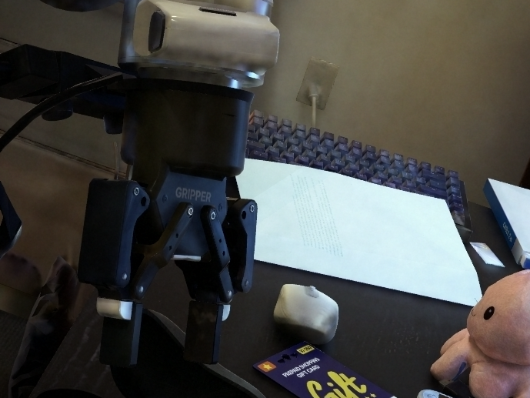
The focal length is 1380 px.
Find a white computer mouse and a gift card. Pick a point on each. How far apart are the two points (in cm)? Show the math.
White computer mouse: pixel (306, 312), depth: about 133.3 cm
Gift card: pixel (315, 367), depth: about 129.3 cm
Difference in the image plane: about 4.9 cm
Depth difference = 133.3 - 129.3 = 4.0 cm
Total distance = sqrt(difference in the image plane^2 + depth difference^2) = sqrt(4.9^2 + 4.0^2) = 6.3 cm
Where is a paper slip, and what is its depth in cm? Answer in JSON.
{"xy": [489, 256], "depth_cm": 170.0}
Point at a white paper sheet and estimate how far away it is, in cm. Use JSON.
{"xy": [350, 240], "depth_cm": 155.7}
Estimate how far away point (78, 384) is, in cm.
114.3
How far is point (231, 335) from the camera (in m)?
1.306
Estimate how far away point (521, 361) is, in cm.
130.2
